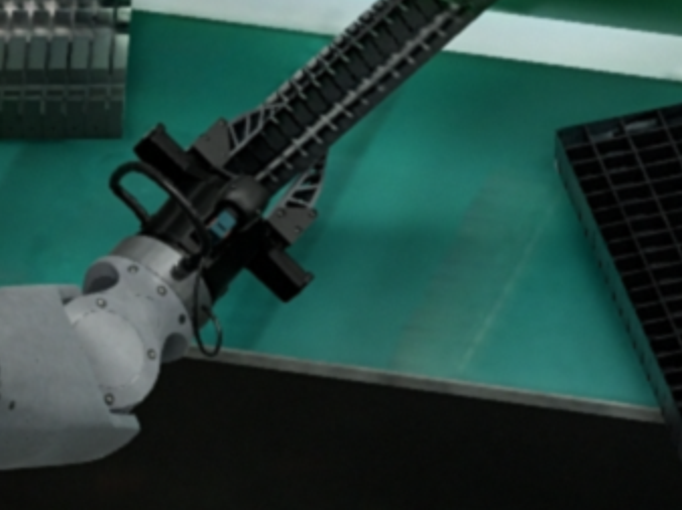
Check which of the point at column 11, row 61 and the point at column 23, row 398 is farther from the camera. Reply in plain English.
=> The point at column 11, row 61 lies farther out.
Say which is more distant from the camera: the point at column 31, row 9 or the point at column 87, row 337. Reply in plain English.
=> Probably the point at column 31, row 9.
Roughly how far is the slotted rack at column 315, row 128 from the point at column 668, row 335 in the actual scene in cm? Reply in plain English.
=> I'd say 31 cm.
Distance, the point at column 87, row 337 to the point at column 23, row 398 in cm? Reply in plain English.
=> About 13 cm, straight-line.
